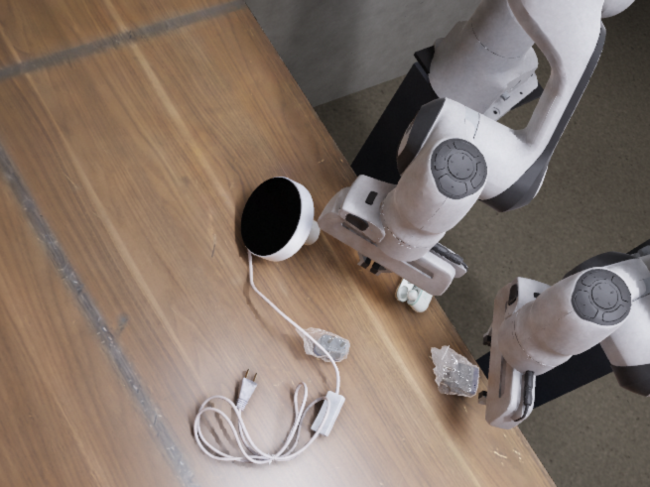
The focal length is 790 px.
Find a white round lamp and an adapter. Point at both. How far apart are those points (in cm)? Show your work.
White round lamp: at (280, 203), depth ≈ 112.6 cm
Adapter: at (336, 347), depth ≈ 110.5 cm
Difference across the image ≈ 21.8 cm
Depth difference = 112.6 - 110.5 = 2.1 cm
Straight-line distance = sqrt(difference across the image^2 + depth difference^2) = sqrt(21.8^2 + 2.1^2) = 21.9 cm
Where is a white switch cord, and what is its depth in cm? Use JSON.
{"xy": [331, 417], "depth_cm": 109.0}
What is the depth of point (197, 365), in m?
1.087
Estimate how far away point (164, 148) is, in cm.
120.0
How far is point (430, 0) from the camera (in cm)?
220.3
